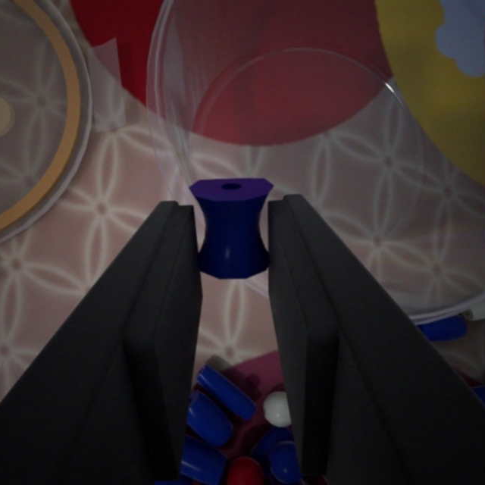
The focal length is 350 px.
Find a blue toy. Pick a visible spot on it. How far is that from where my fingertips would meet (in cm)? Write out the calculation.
Where the fingertips would meet: at (233, 251), depth ≈ 7.5 cm
Blue toy: at (220, 251), depth ≈ 6.6 cm
Ahead = object depth - fingertip depth = 6.6 - 7.5 = -0.9 cm
Right of the fingertips ≈ -0.3 cm
Down from the fingertips ≈ 0.0 cm
Total distance = √(ahead² + right² + down²) = √((-0.9)² + (-0.3)² + 0.0²) = 0.9 cm
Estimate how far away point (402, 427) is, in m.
0.023
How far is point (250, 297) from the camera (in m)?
0.180
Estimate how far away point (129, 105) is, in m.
0.181
